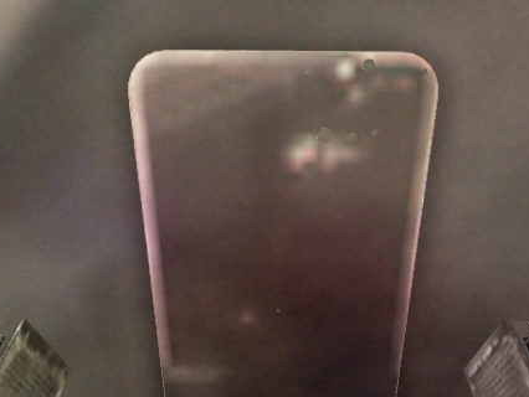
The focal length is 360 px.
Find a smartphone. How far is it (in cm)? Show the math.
Position in the image: (299, 299)
Edges: (144, 223), (420, 223)
Apparent span = 420 - 144 = 276 px
Physical span ≈ 7.9 cm
Depth = focal length × physical span / apparent span = 360 × 7.9 / 276 = 10.3 cm
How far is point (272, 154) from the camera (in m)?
0.095
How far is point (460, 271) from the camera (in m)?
0.115
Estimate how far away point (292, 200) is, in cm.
9.9
